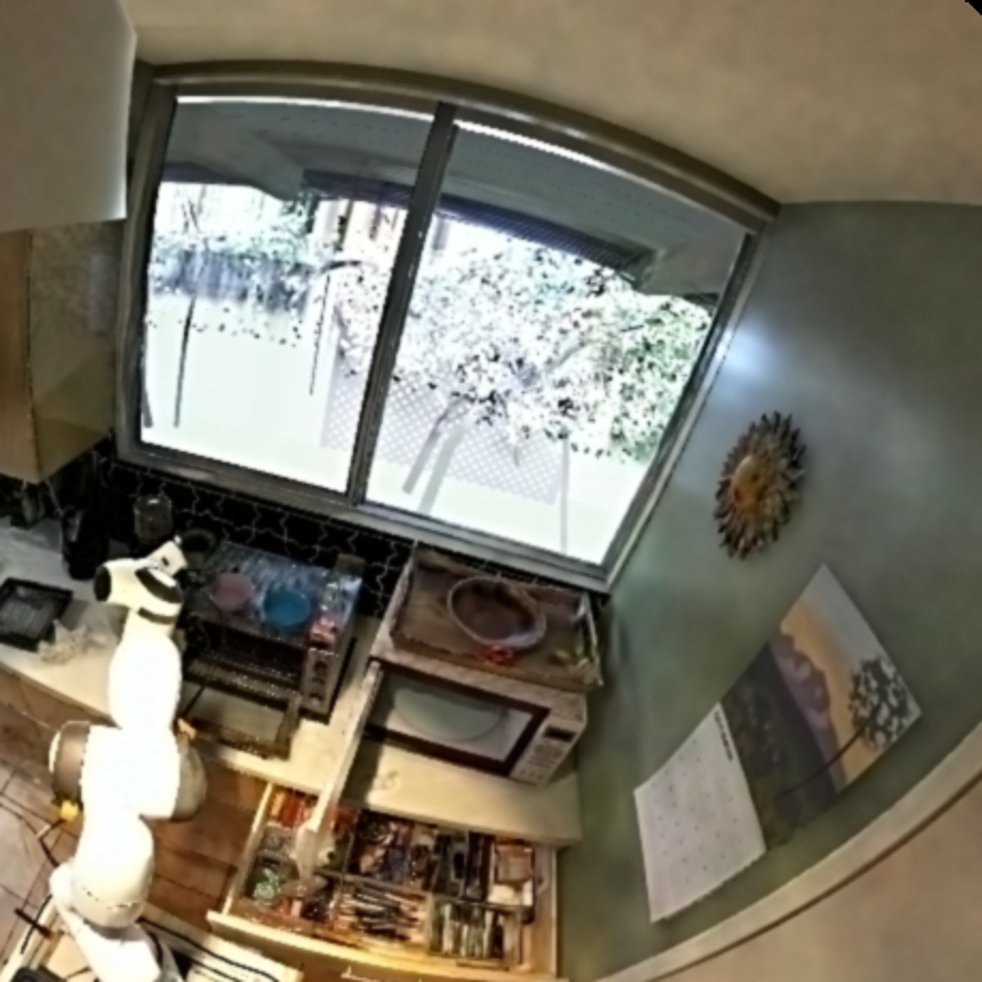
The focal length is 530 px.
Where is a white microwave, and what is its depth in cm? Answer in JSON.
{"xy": [546, 711], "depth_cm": 114.7}
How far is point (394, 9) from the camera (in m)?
0.493
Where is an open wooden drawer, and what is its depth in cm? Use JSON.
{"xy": [518, 980], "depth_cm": 89.5}
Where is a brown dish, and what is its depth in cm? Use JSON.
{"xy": [497, 625], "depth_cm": 129.9}
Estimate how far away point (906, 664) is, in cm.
45.6
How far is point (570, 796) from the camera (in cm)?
129.8
